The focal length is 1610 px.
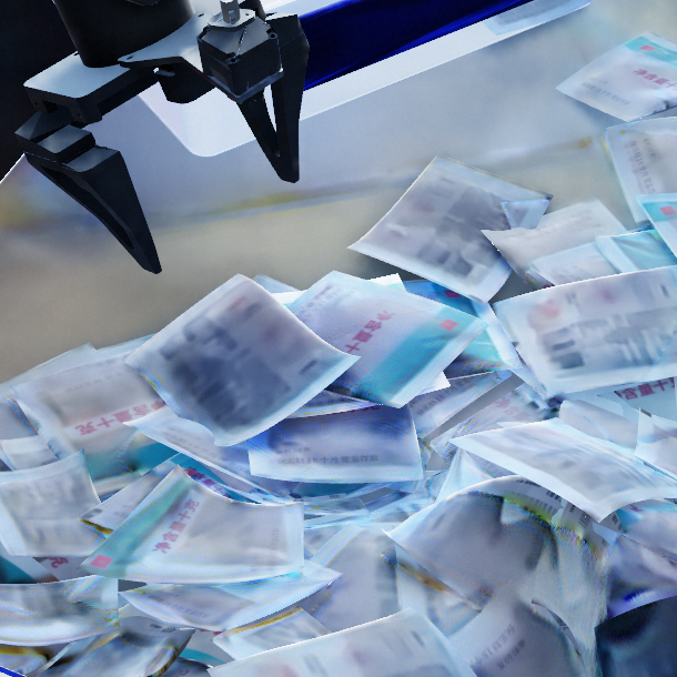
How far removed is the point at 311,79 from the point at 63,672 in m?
0.39

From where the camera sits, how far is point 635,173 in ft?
3.13

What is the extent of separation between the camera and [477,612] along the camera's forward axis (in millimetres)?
679

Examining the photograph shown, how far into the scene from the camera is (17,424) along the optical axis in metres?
0.79

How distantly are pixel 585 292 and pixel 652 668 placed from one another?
255 mm

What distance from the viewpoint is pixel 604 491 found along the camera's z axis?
69.0 centimetres

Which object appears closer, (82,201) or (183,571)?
(183,571)

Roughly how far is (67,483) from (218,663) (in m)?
0.14

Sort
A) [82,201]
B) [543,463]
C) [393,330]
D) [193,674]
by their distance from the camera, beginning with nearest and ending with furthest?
1. [193,674]
2. [543,463]
3. [82,201]
4. [393,330]

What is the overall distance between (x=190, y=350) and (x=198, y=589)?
6.84 inches

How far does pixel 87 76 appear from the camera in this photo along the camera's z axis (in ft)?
2.37

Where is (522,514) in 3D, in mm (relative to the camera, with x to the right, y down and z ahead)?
(79, 76, 694)

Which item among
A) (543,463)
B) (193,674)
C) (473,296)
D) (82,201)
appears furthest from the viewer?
(473,296)

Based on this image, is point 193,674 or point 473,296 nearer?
point 193,674

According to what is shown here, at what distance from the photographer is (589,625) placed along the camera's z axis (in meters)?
0.66

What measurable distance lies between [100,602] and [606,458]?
0.23m

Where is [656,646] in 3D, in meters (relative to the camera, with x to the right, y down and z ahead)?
(0.131, 0.127, 0.661)

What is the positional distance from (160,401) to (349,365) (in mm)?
98

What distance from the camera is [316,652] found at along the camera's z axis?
2.090 feet

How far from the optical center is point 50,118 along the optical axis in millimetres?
750

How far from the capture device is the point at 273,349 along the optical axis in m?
0.81

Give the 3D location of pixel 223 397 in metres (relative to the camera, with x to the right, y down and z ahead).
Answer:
(-0.057, 0.029, 0.796)

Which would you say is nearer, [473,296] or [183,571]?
[183,571]
